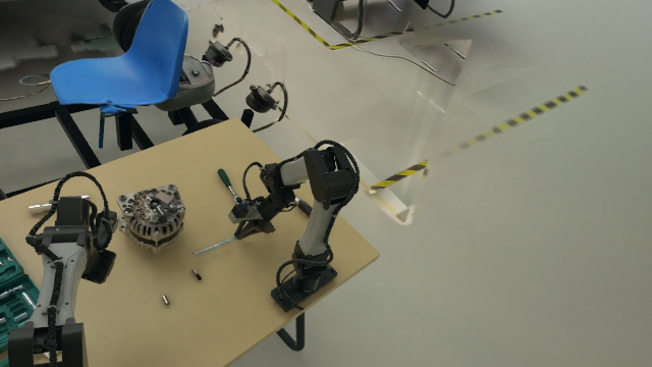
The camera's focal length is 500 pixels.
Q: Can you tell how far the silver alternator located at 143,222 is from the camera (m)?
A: 1.27
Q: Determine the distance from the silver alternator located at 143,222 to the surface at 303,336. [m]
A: 0.95
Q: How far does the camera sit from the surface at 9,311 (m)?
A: 1.15
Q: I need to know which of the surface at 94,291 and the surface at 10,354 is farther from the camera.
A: surface at 94,291
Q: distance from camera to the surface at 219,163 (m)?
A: 1.66
